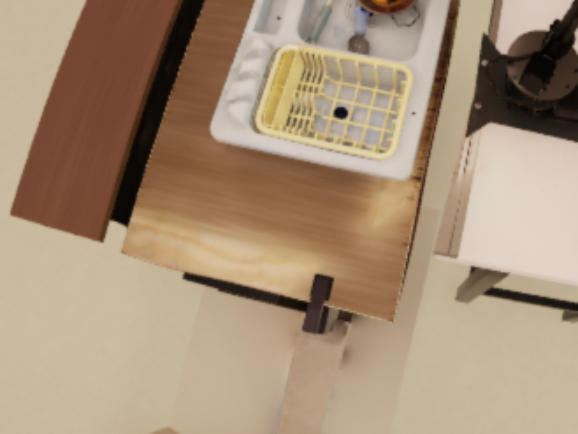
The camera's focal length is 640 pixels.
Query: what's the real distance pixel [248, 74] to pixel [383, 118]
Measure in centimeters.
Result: 19.3
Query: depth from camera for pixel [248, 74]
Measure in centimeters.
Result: 83.2
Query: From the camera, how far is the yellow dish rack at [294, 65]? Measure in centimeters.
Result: 83.1
